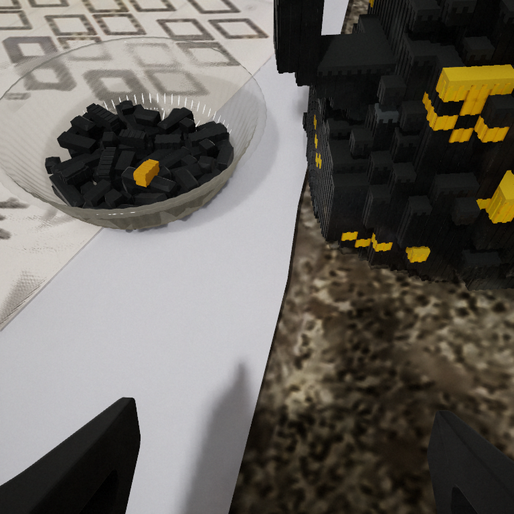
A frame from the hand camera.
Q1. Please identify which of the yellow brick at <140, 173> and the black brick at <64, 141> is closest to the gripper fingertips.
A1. The yellow brick

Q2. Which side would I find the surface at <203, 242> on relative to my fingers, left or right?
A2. Left

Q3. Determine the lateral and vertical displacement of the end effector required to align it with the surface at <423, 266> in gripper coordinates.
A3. Right: 2.5 inches and down: 0.7 inches

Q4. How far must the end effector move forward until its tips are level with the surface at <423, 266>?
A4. 4.6 inches

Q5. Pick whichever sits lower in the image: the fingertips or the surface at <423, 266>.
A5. The fingertips

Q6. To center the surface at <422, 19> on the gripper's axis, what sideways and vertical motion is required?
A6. Right: 1.7 inches and up: 3.2 inches

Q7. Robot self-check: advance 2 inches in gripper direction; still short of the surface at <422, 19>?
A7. Yes

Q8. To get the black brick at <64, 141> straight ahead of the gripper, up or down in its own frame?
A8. Up

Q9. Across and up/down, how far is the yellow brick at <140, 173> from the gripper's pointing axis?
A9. Left: 2.9 inches and up: 0.5 inches

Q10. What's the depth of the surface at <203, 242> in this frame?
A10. 9.9 inches

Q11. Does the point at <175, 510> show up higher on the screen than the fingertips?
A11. No

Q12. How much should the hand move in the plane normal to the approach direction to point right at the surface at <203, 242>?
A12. Left: 1.7 inches and down: 1.0 inches

